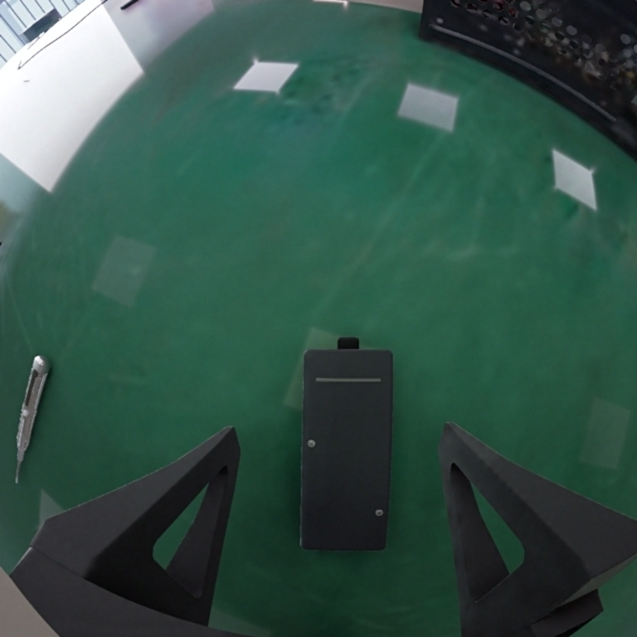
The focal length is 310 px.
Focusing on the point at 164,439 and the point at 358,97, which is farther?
the point at 358,97

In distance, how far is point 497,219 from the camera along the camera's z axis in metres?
0.190

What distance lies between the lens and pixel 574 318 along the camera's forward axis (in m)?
0.171

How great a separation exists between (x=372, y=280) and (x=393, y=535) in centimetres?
15.8

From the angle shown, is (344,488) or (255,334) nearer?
(344,488)

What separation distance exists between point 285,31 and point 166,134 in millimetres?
207

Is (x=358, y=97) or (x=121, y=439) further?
(x=358, y=97)

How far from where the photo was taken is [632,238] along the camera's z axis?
7.04 inches

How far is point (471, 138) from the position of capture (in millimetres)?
207

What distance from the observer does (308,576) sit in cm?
15.0

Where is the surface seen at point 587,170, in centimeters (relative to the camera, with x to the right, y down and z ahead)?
(25.9, -14.3, 19.6)

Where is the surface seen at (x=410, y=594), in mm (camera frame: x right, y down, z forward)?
(60, 180, 141)

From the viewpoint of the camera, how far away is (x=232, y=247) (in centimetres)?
19.9

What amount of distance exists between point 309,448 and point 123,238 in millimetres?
209

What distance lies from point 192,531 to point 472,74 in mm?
413

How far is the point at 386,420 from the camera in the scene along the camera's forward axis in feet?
0.450

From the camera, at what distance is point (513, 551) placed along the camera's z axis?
0.140 m
